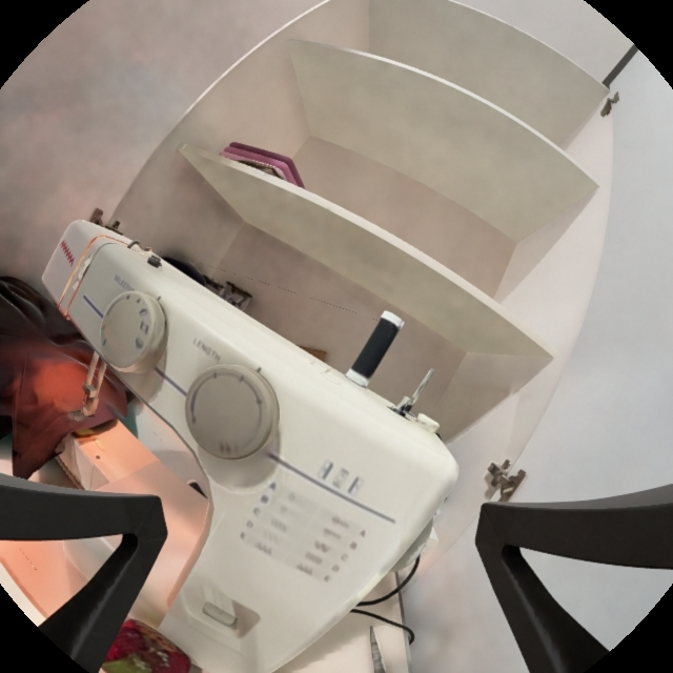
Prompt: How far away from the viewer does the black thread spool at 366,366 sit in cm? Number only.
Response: 20.6

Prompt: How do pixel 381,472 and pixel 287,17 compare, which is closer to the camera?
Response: pixel 381,472

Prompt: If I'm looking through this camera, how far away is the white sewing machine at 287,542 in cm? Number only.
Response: 11.8

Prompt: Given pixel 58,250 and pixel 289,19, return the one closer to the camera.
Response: pixel 58,250

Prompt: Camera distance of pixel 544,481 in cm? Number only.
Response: 27.0

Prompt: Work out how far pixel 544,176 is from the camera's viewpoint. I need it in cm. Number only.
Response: 50.8

